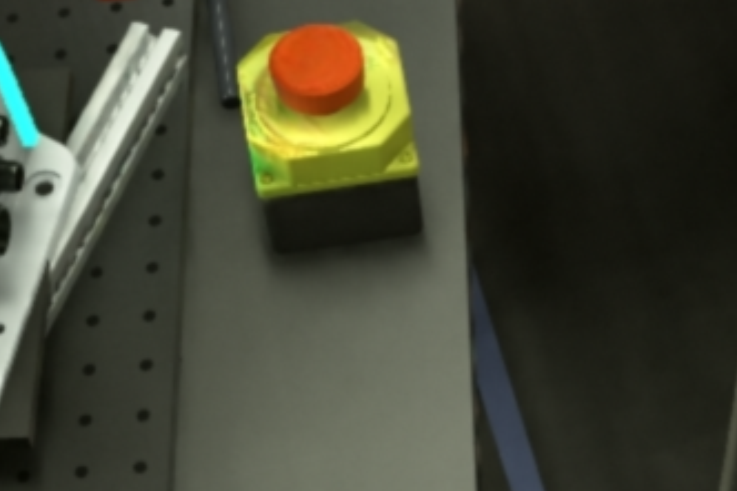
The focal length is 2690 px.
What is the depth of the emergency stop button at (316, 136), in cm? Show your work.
True size ≈ 7.1 cm
Opposite edges: (248, 147), (412, 122)
Size in pixels = √((412 − 248)² + (147 − 122)²) = 166 px
Depth = focal length × true size / size in pixels = 2690 × 7.1 / 166 = 115.1 cm
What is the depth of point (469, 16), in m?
2.468
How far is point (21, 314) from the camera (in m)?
1.149
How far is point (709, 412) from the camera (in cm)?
218.6
